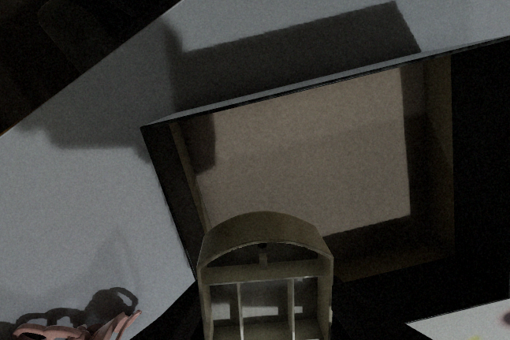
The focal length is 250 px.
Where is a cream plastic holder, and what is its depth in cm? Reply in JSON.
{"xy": [277, 293], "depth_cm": 10.2}
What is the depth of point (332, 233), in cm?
22.3
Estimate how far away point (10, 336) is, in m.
0.234
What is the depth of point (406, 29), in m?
0.184
